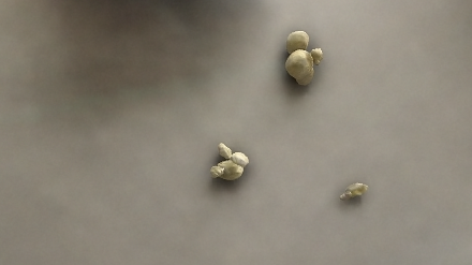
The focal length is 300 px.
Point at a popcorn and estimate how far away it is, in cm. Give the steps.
Pixel: (300, 64)
Opposite edges: (286, 42), (313, 69)
Span in the image = sqrt((313 - 286)**2 + (69 - 42)**2) = 38 px
True span ~ 2.3 cm
Distance = focal length * true span / span in the image = 300 * 2.3 / 38 = 18.2 cm
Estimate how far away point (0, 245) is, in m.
0.17
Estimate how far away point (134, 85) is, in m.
0.18
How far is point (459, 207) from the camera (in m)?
0.17
